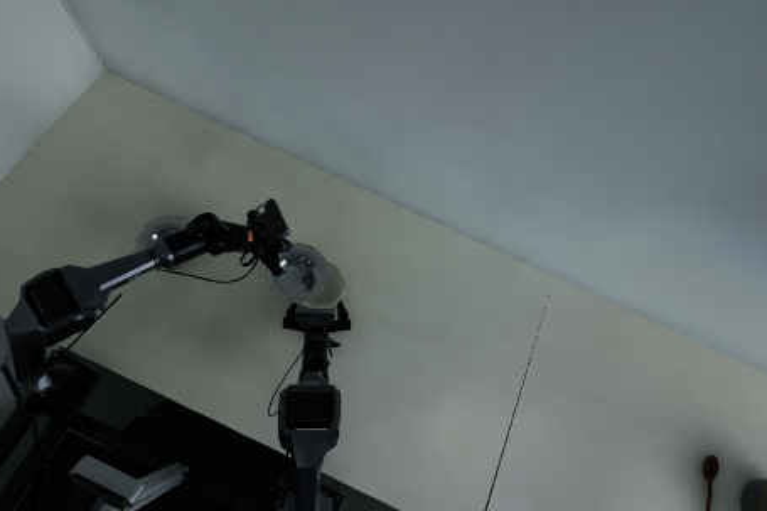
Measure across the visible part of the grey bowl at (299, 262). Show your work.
True size ≈ 14.0 cm
Opposite edges: (273, 291), (323, 258)
Apparent size = sqrt((323 - 273)^2 + (291 - 258)^2) = 60 px
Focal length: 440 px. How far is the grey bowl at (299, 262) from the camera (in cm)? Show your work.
Distance = focal length * true size / apparent size = 440 * 14.0 / 60 = 102.7 cm
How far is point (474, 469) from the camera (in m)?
1.05
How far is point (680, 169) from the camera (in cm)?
75.0
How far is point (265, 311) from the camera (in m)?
1.11
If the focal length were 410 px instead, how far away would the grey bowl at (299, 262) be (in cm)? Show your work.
Distance = focal length * true size / apparent size = 410 * 14.0 / 60 = 95.7 cm
